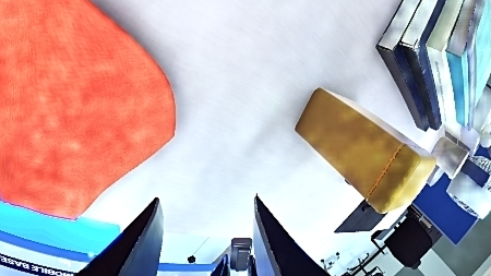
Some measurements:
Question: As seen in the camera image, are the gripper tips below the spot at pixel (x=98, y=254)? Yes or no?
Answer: no

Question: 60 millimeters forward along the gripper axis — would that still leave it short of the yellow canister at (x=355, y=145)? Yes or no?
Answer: yes

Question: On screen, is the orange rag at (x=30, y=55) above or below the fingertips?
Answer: above

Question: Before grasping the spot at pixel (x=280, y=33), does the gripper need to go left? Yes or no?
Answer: no

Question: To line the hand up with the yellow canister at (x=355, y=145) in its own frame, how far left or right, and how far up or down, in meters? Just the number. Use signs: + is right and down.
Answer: [+0.120, +0.022]

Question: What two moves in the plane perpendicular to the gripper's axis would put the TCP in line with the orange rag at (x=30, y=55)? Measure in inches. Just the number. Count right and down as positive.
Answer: [-3.9, -2.7]

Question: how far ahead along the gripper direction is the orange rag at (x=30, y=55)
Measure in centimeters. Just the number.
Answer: 3.4

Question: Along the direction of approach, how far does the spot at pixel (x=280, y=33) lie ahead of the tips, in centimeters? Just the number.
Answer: 13.0

